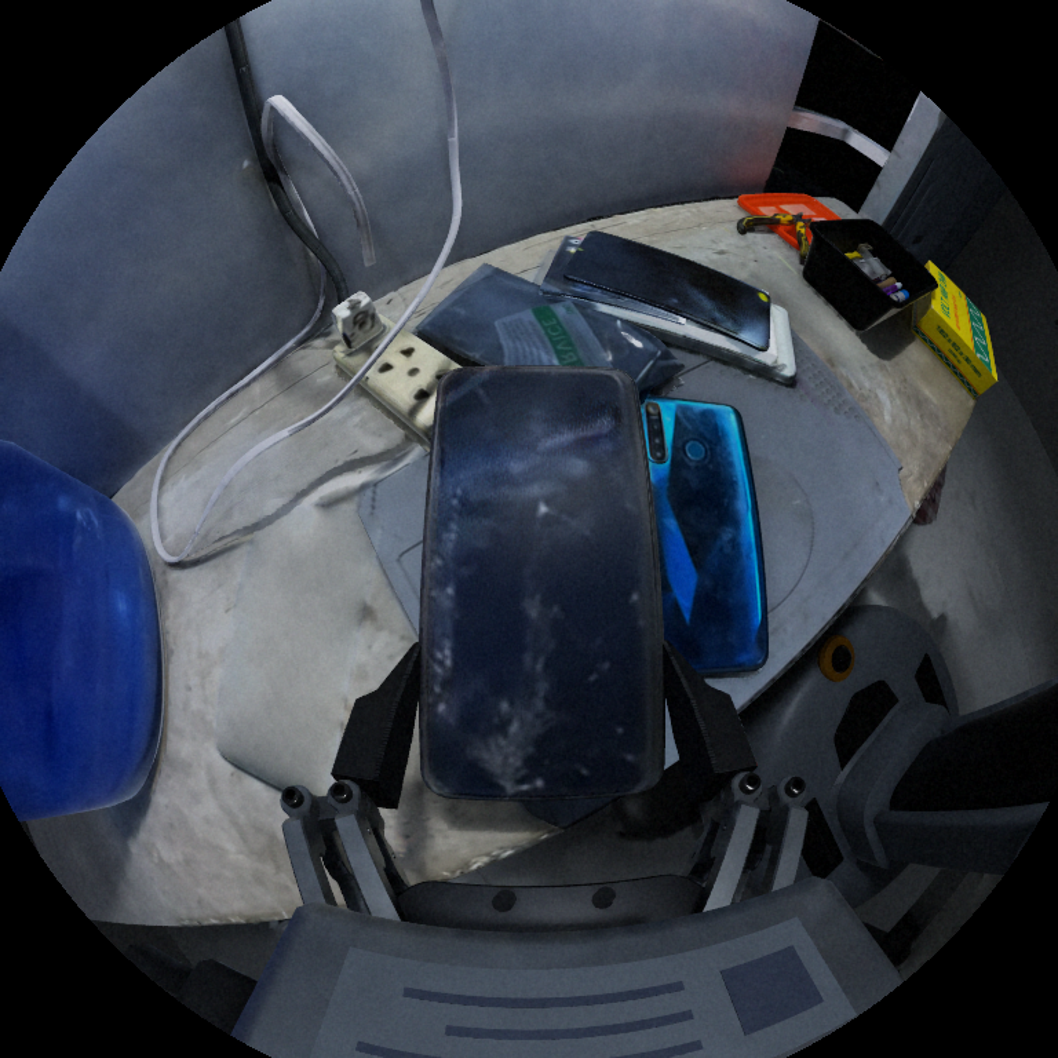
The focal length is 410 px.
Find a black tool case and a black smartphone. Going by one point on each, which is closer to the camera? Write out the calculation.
Black tool case: at (827, 250), depth: about 23.3 cm
Black smartphone: at (502, 533), depth: about 14.5 cm
Depths: 14.5 < 23.3
Closer to the camera: black smartphone
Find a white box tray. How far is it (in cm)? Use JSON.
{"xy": [719, 338], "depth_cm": 23.4}
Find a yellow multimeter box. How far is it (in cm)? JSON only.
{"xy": [929, 327], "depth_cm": 24.9}
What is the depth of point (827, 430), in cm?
23.2
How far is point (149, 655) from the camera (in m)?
0.175
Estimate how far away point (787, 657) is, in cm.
19.0
